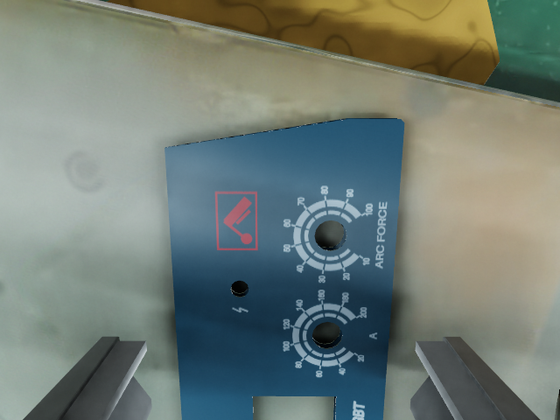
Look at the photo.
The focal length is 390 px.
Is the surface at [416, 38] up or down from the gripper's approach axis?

Shift up.

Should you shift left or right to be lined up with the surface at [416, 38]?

The answer is right.

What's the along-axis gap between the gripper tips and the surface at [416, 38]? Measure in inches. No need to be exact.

15 inches ahead.

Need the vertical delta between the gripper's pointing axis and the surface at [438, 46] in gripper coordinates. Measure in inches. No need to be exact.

You need 6 inches up.

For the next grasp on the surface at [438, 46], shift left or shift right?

Right, as far as I can tell.

